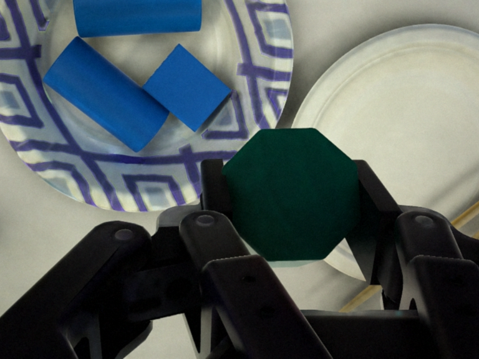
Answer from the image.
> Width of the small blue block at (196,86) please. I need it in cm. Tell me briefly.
My estimate is 3.6 centimetres.
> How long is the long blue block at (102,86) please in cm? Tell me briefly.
Probably 6.0 centimetres.
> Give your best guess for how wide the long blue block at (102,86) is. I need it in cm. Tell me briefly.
2.9 centimetres
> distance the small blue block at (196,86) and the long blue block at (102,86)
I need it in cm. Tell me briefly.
approx 4.8 centimetres
